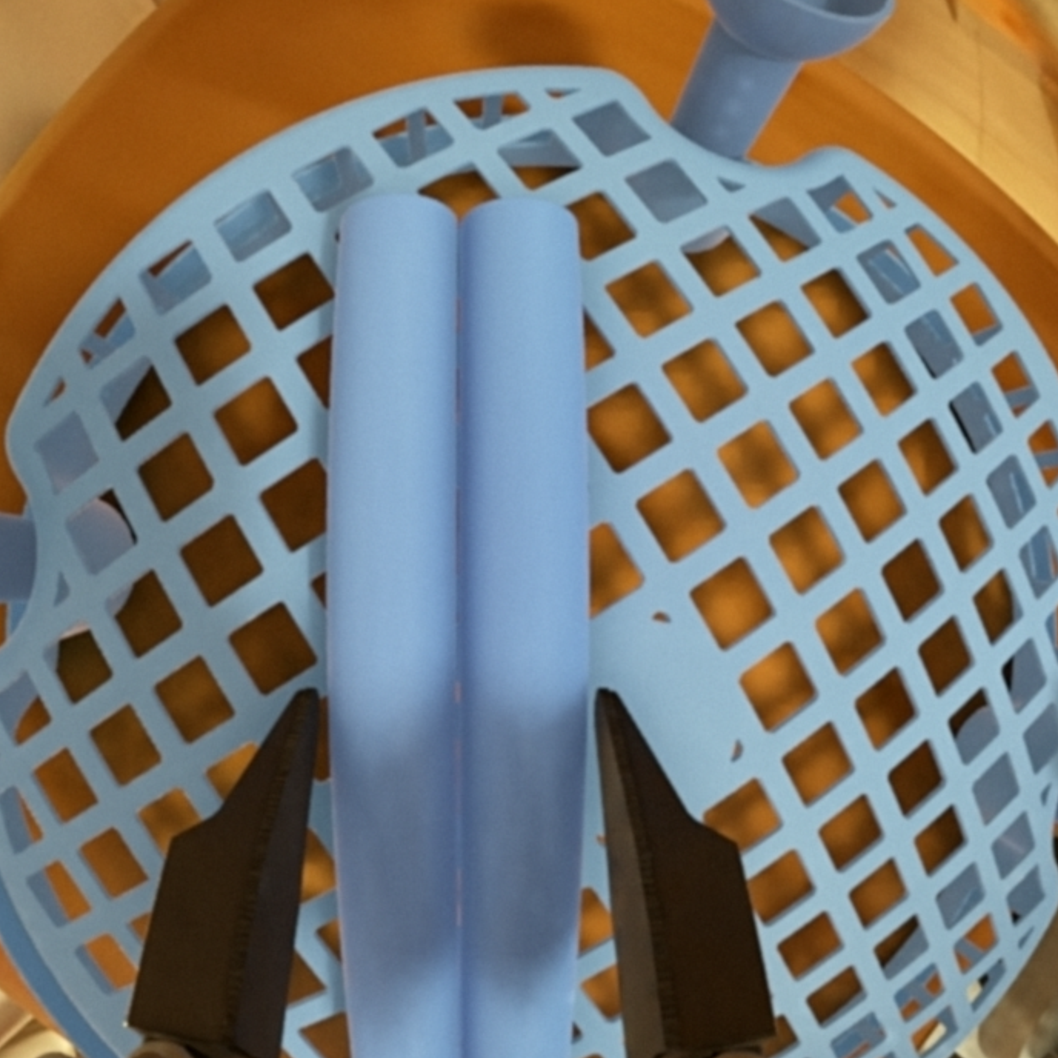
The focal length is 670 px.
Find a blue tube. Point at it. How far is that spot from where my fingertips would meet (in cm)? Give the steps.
Where the fingertips would meet: at (456, 695), depth ≈ 11.0 cm
Blue tube: at (517, 928), depth ≈ 9.8 cm
Forward = object depth - fingertip depth = 9.8 - 11.0 = -1.2 cm
Right of the fingertips ≈ 1.0 cm
Down from the fingertips ≈ 3.7 cm
Straight-line distance = sqrt(forward^2 + right^2 + down^2) = sqrt((-1.2)^2 + 1.0^2 + 3.7^2) = 4.0 cm
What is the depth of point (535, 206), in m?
0.100
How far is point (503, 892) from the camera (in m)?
0.098
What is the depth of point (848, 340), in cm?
12.1
